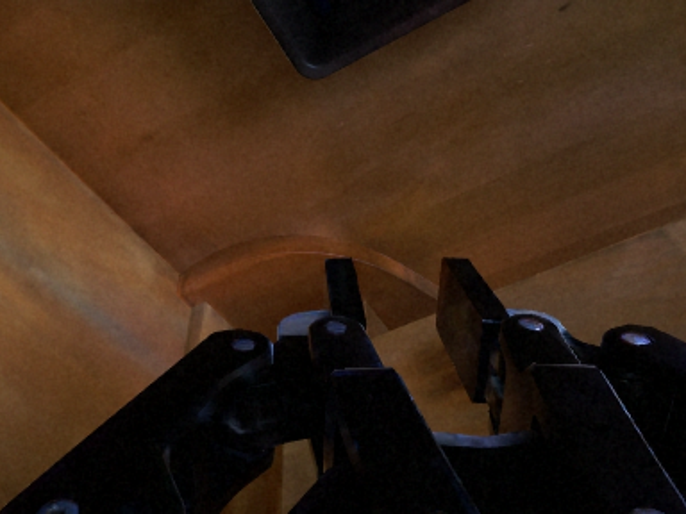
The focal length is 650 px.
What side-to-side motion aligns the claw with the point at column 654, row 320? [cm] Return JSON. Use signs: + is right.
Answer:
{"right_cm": 9.5}
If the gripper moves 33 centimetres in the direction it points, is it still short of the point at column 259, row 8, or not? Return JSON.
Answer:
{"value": false}
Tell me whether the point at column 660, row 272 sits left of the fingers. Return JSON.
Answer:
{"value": false}
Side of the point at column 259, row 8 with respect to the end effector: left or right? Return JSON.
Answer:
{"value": "left"}
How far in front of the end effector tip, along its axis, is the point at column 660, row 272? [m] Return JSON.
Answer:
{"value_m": 0.047}
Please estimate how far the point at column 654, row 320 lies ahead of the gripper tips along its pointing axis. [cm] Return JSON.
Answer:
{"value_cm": 3.1}
